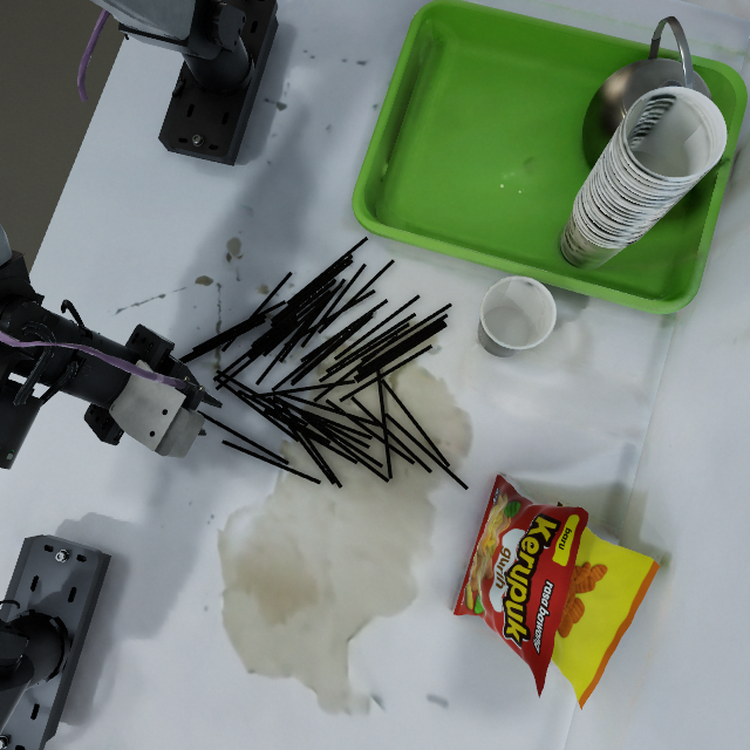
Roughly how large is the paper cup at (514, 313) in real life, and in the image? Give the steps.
Real size ~ 8.2 cm
Edge pixels: (478, 329), (553, 298)
Size in the image = sqrt((553 - 478)**2 + (329 - 298)**2) = 81 px
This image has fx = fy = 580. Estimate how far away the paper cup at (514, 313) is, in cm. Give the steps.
Distance = focal length * real size / size in the image = 580 * 8.2 / 81 = 58.7 cm
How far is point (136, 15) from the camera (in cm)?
45.3
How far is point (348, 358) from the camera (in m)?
0.627
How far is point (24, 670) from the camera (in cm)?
46.6
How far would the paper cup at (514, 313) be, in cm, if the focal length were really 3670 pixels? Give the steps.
Distance = focal length * real size / size in the image = 3670 * 8.2 / 81 = 371.5 cm
